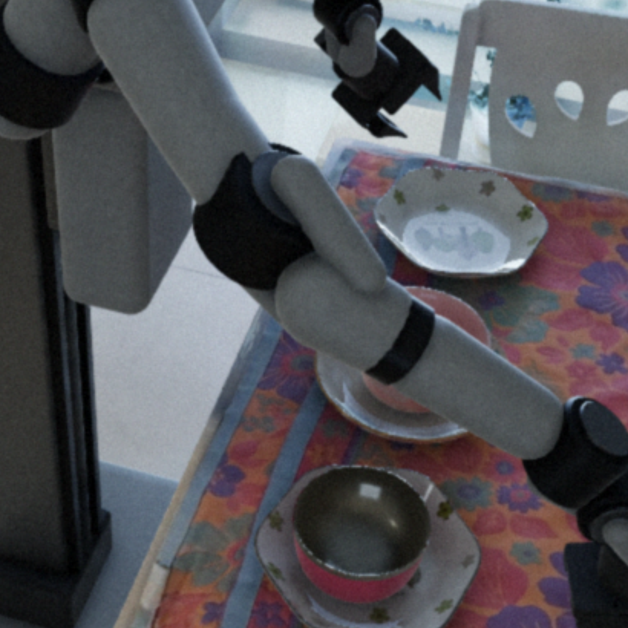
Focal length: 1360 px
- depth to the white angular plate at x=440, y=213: 5.3 feet
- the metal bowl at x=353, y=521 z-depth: 4.1 feet
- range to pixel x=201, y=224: 3.1 feet
